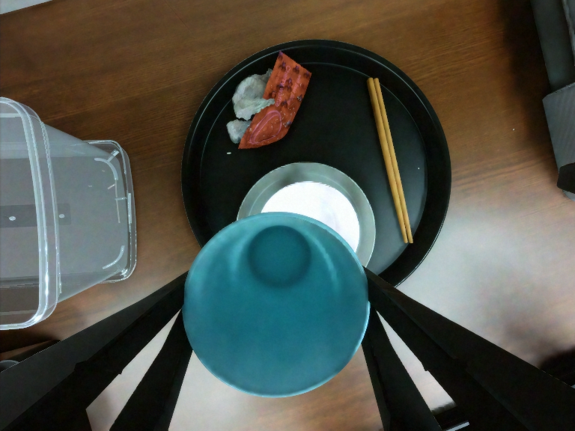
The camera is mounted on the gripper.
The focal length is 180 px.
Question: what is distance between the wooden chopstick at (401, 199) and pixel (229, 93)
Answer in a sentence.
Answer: The distance is about 11.0 in.

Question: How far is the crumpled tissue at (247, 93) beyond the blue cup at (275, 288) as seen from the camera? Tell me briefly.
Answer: 3.0 in more distance.

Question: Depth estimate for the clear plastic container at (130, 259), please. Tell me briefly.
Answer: 9.5 in.

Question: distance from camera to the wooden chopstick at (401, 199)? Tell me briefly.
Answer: Somewhere near 10.1 in.

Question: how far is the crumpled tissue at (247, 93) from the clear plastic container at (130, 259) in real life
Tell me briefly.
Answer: Around 10.5 in, point to point.

